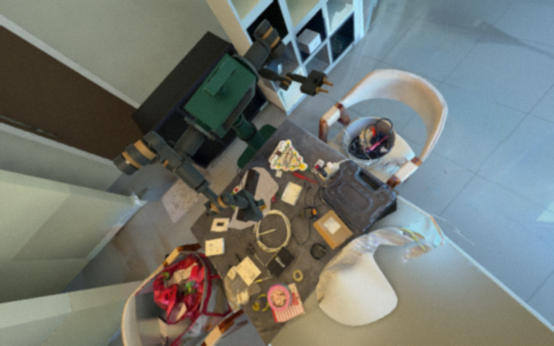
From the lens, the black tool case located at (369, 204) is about 0.9 metres away.
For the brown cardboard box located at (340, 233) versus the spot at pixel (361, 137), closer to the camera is the brown cardboard box located at (340, 233).
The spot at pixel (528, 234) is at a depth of 1.3 metres.
